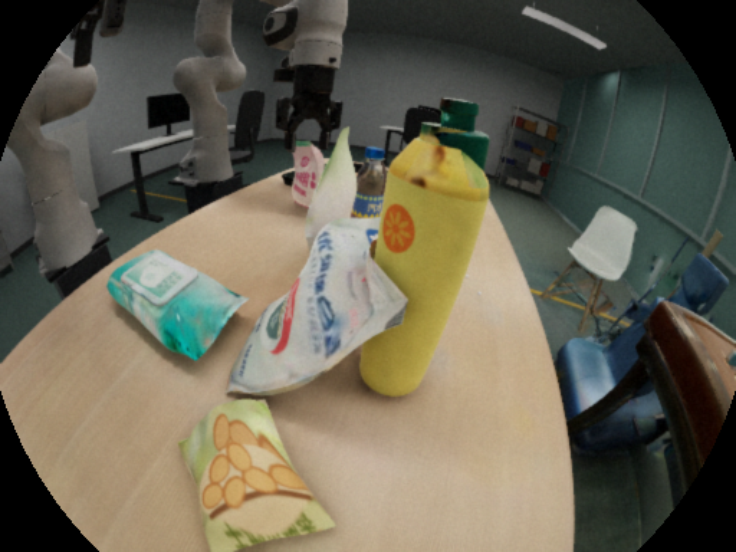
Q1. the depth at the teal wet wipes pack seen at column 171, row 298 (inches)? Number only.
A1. 8.3

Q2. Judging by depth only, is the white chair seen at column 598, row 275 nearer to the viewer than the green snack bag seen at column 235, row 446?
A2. no

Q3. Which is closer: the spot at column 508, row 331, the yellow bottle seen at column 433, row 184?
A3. yellow bottle seen at column 433, row 184

